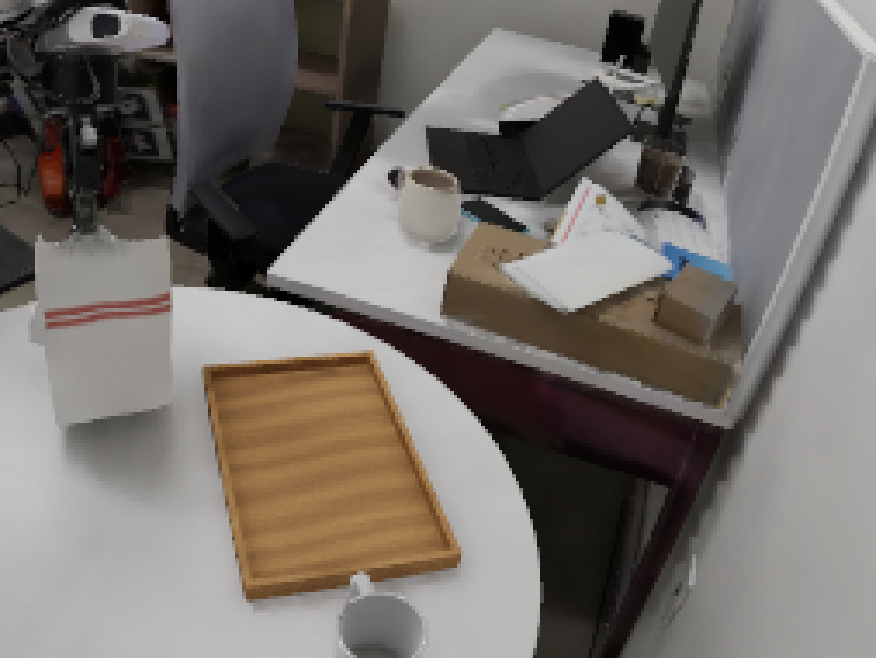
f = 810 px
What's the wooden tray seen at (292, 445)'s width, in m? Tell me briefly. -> About 0.21 m across.
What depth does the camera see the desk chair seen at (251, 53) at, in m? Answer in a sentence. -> It's about 1.93 m away.
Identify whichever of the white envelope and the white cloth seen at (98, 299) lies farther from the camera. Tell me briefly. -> The white envelope, I'd say.
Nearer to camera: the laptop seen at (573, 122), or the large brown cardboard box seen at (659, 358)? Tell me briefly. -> the large brown cardboard box
